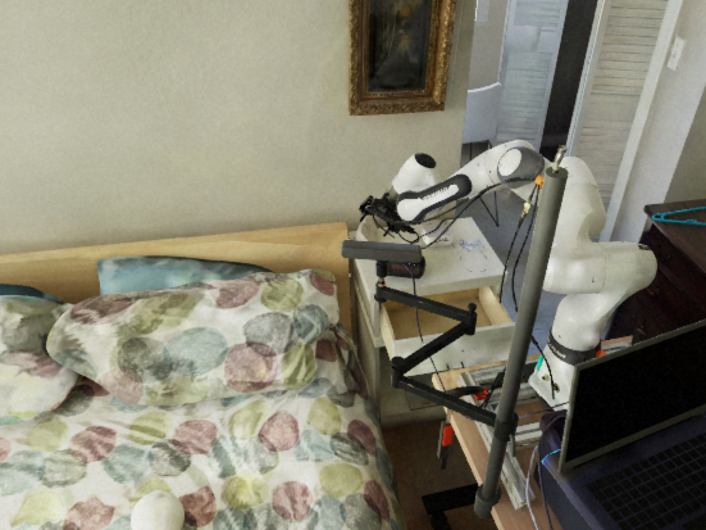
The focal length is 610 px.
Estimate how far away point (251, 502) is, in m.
1.575
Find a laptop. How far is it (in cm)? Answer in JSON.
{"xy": [672, 520], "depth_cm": 102.0}
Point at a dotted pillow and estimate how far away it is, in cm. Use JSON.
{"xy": [133, 357], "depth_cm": 178.3}
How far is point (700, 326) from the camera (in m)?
1.054
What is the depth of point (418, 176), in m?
1.801
